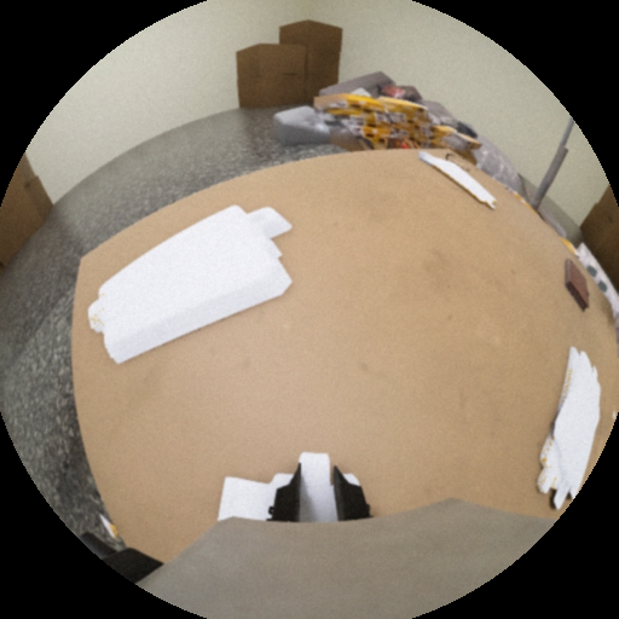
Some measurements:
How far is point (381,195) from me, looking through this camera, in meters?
0.312 m
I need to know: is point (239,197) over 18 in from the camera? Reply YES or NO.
NO
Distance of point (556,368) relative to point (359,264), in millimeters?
317 mm
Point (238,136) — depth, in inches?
41.3 in
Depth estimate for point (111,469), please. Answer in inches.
4.0 in
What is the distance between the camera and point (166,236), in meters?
0.246 m
